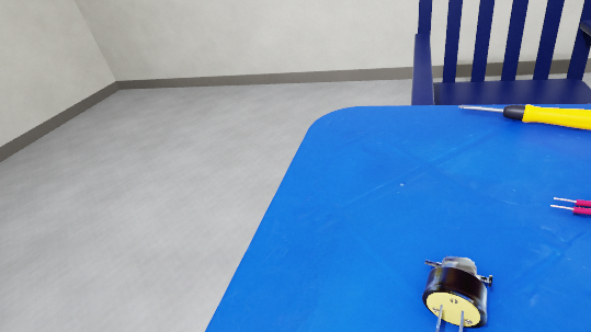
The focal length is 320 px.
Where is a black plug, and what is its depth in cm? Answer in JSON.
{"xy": [454, 277], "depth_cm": 20.4}
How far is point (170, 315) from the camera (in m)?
1.078
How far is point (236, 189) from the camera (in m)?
1.575
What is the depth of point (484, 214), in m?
0.284
